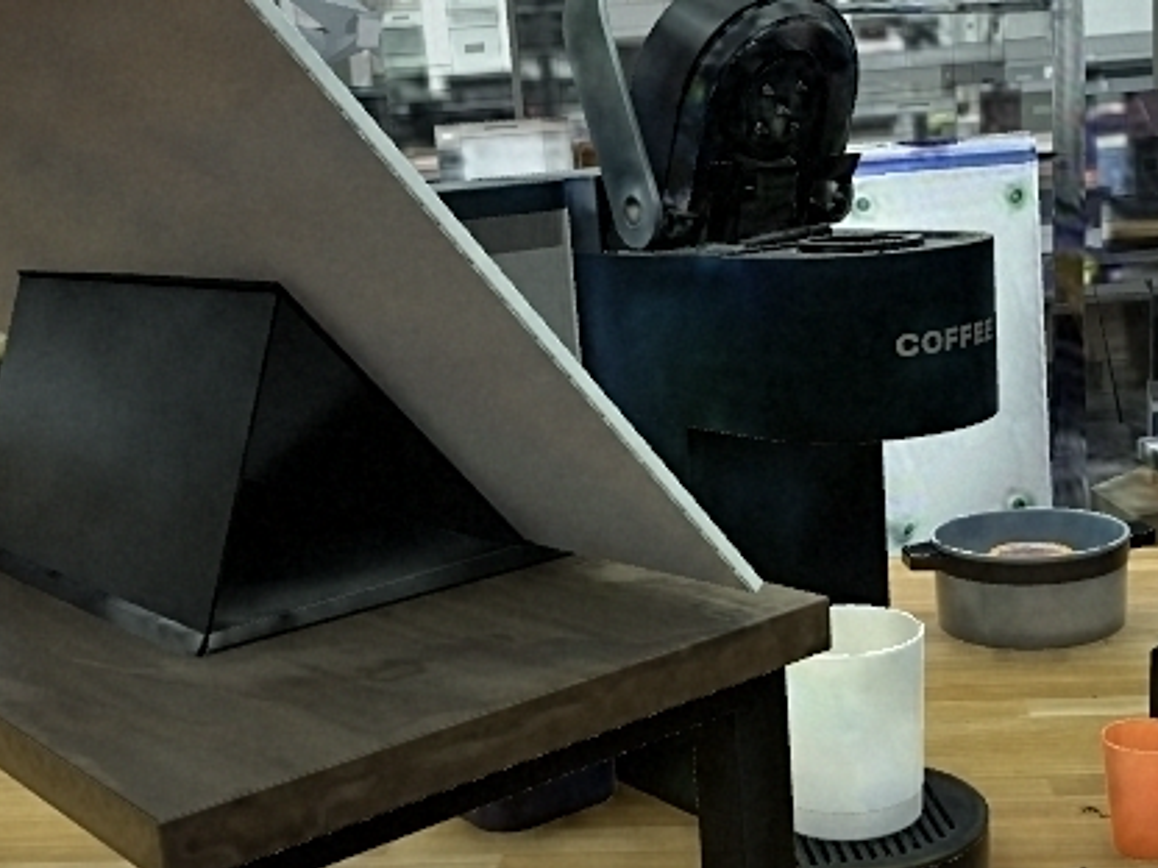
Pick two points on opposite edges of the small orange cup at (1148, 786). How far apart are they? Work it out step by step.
True span ≈ 6.4 cm
Edges: (1148, 717), (1148, 859)
Span in pixels = 859 - 717 = 142 px
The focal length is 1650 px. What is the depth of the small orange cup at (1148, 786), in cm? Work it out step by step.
Distance from the camera = focal length * true span / span in pixels = 1650 * 6.4 / 142 = 74.4 cm
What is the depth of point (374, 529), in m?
0.557
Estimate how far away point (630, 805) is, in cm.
82.6
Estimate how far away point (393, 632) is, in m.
0.461
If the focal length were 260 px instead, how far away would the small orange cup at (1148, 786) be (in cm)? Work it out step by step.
Distance from the camera = focal length * true span / span in pixels = 260 * 6.4 / 142 = 11.7 cm
